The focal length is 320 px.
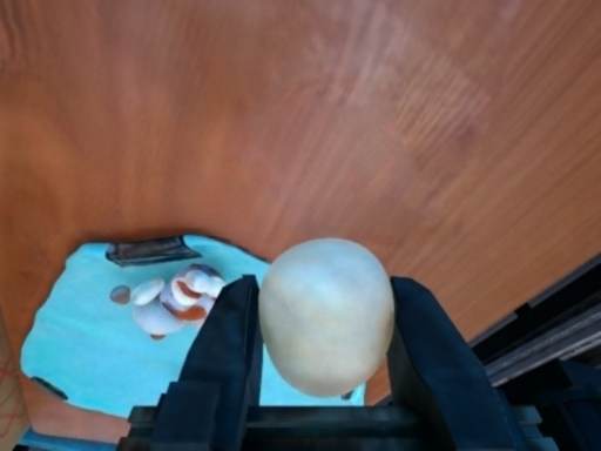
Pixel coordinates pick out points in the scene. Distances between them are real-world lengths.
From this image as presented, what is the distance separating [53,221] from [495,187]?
237mm

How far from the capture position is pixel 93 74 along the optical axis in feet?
0.414

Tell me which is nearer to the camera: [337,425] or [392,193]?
[337,425]

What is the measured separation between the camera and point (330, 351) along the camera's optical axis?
84 mm

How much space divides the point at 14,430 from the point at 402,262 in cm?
45.4

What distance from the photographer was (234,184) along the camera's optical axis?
0.159 m

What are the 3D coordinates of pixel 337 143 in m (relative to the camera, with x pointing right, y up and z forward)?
(0.017, 0.037, 0.145)

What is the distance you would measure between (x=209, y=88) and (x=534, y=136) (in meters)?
0.145

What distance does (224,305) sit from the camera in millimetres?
91

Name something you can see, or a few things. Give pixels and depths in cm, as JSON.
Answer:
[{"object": "white rounded ovoid", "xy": [337, 344], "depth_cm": 8.3}]

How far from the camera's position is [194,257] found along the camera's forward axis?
18.7 cm

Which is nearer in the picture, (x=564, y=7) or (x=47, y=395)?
(x=564, y=7)

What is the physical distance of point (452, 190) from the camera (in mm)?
161

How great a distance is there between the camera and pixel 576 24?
0.115 metres

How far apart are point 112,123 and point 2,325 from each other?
22.1 centimetres

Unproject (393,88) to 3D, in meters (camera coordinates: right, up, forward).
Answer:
(0.038, 0.056, 0.130)

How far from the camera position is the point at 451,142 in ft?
0.475

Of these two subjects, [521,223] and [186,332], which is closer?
[521,223]
